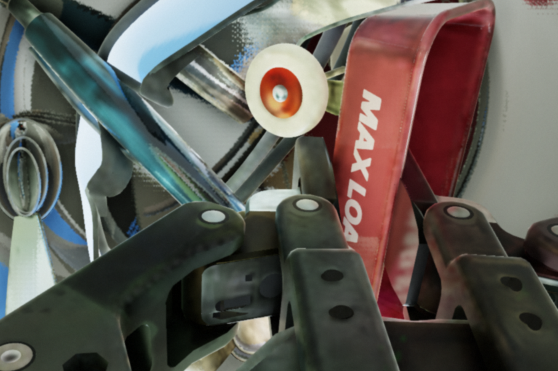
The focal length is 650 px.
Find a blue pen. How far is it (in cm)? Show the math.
Location: (139, 139)
Edges: (106, 129), (140, 95)
Size in the image = sqrt((140 - 106)**2 + (129 - 95)**2) = 48 px
True size ~ 1.3 cm
Distance = focal length * true size / size in the image = 650 * 1.3 / 48 = 17.6 cm
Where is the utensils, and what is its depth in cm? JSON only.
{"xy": [21, 150], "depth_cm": 19.1}
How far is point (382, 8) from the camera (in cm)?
12.1
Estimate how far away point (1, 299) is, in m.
0.185
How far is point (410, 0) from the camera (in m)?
0.113
